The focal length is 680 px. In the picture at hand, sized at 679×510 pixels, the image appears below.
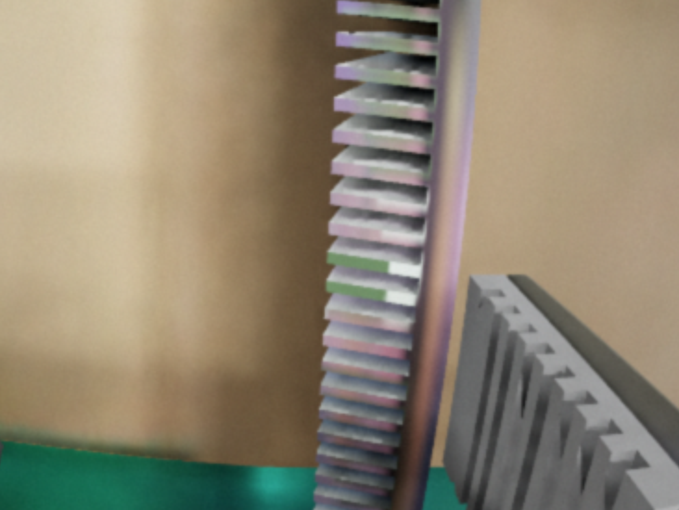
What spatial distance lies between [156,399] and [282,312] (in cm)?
3.0

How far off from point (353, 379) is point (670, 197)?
82 mm

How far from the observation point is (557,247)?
12.5 cm

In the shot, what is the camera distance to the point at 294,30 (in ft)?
0.35

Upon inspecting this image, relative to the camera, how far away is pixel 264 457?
0.13m

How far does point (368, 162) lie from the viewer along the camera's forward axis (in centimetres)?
7.2

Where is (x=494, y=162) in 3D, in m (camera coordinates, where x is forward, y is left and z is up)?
(0.118, -0.027, 0.016)

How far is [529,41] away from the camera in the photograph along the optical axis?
111 millimetres

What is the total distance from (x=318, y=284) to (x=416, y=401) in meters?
0.05

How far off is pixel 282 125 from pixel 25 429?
7.9 centimetres

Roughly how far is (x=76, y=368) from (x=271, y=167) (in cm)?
5.3

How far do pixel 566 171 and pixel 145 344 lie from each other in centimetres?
8.4

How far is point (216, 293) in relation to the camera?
0.12 metres

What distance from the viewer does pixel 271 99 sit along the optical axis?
10.9 centimetres

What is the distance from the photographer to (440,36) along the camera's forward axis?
64 millimetres

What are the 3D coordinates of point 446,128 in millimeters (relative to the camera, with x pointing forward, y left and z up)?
(67, -11, 13)

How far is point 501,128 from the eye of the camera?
11.6 centimetres

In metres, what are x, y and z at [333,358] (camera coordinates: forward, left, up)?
(0.079, 0.001, -0.012)
